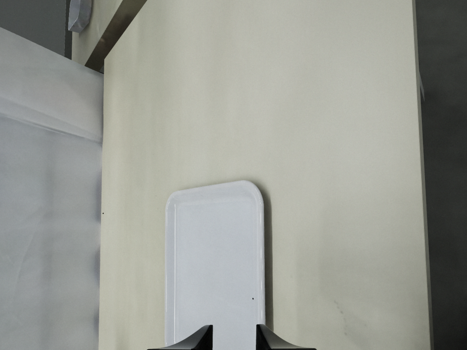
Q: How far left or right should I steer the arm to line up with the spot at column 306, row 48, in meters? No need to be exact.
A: 0.07 to the right
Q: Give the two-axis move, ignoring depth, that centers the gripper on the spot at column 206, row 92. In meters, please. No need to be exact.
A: 0.04 to the left, 0.27 up
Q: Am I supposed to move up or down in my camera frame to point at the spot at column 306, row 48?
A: up
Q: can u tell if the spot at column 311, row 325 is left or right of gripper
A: right
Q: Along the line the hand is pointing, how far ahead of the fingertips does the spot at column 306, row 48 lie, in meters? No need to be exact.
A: 0.04
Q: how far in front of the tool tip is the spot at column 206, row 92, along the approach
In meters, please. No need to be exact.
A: 0.15
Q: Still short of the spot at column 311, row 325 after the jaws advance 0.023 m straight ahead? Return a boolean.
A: True
